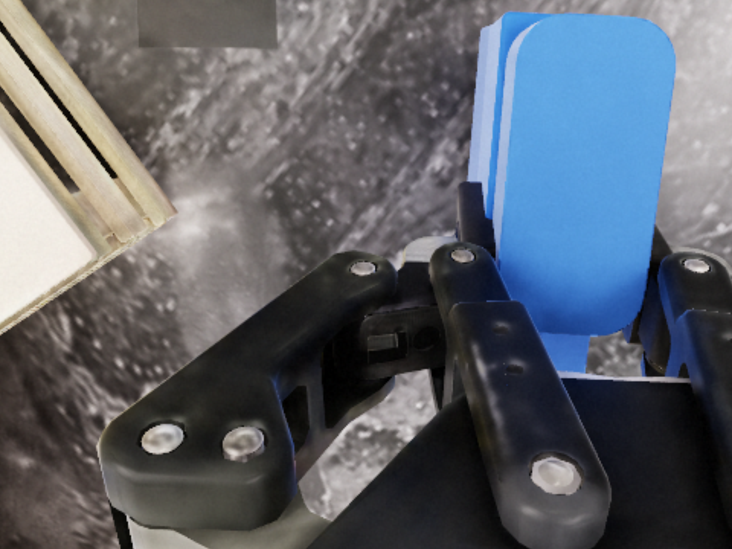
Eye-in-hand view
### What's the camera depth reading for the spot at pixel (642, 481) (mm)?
80 mm

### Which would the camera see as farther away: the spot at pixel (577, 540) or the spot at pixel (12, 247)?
the spot at pixel (12, 247)

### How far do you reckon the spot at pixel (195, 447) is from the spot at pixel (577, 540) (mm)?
45 mm

